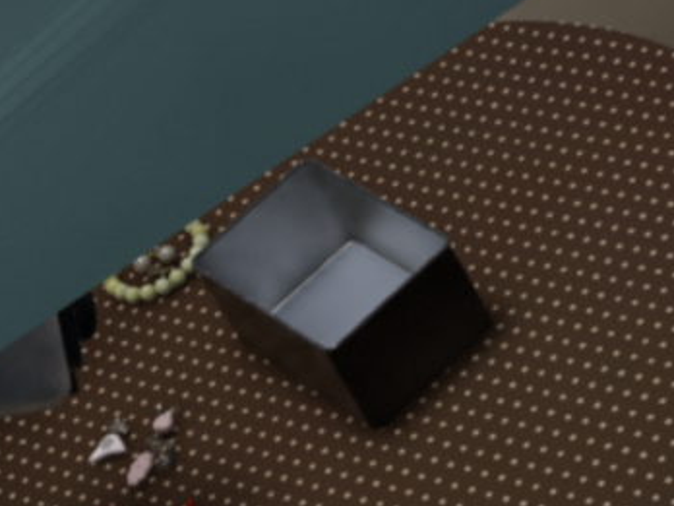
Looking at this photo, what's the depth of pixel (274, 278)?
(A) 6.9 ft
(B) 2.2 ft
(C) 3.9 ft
A
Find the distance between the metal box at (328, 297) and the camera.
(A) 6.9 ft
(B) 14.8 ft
A
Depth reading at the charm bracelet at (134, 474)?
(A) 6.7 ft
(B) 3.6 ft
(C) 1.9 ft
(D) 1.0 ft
A
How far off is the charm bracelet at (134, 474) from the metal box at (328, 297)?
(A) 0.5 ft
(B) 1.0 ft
A
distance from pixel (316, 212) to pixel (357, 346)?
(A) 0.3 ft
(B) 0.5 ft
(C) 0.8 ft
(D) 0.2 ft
B
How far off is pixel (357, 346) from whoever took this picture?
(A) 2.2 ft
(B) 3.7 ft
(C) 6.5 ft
C
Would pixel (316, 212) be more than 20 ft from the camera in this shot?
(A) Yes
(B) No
B
